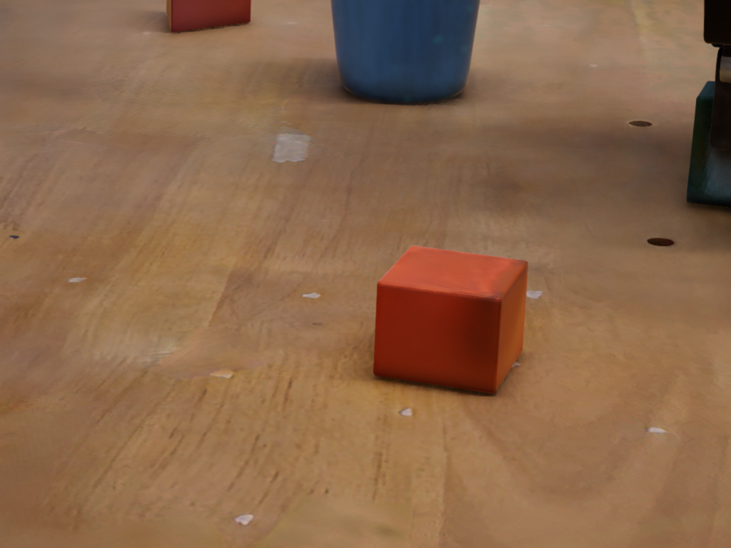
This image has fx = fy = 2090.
Work out how far the red box at (457, 304) is from the camera's viewpoint.
The red box at (457, 304) sits about 59.3 centimeters away.
Report the depth value at point (313, 506).
Its depth is about 52.5 centimeters.
Which of point (138, 212) and point (547, 52) is at the front, depth-wise?
Point (138, 212) is the nearer one.
How much is the distance from the red box at (457, 304) to point (522, 98)?
Roughly 34.2 centimeters in a straight line.
How far from the camera would you say point (385, 87) is?
90.1 centimeters or so.
Of the two, point (270, 347) and point (579, 78), which is closest to the camera?
Point (270, 347) is in front.
Say how far point (385, 87) is from point (547, 52).
Approximately 13.4 centimeters.
Tell me the distance from the viewpoint to point (522, 98).
Roughly 92.1 centimeters from the viewpoint.
